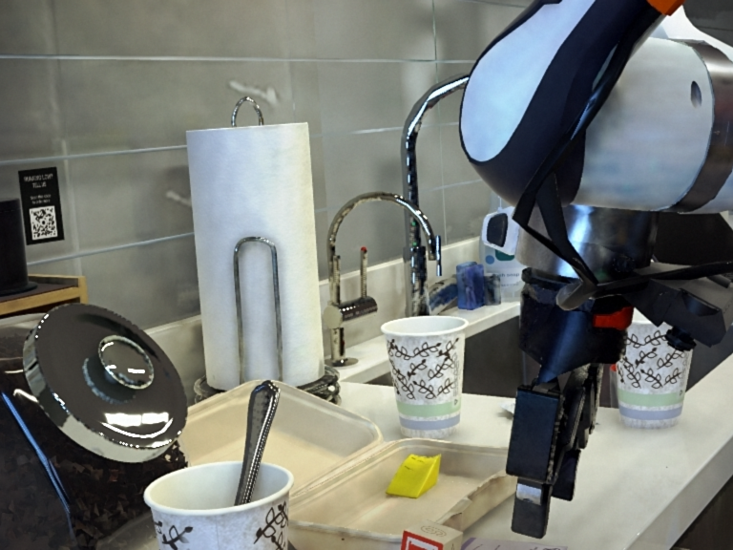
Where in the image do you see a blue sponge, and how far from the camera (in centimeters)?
(471, 296), 177.4 centimeters

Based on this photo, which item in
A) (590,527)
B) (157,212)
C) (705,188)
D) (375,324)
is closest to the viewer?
(705,188)

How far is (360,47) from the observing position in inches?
62.54

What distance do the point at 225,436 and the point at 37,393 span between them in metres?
0.32

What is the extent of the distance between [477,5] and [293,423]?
108.2 centimetres

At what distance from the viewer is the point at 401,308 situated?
1.67 meters

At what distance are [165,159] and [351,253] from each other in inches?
16.11

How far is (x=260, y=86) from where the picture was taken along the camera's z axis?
1392mm

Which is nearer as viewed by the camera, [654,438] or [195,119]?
[654,438]

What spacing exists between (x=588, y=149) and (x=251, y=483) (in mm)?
293

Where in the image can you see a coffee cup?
(420, 389)

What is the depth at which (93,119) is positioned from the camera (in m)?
1.15

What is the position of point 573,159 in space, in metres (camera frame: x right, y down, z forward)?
(0.105, -0.059, 0.551)

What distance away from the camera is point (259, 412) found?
2.258ft

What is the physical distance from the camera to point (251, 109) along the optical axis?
54.27 inches

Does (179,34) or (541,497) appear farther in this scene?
(179,34)

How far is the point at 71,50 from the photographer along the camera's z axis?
112.5cm

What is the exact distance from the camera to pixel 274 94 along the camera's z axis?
1418 millimetres

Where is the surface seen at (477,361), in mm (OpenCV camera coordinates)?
(174, 136, 1694)
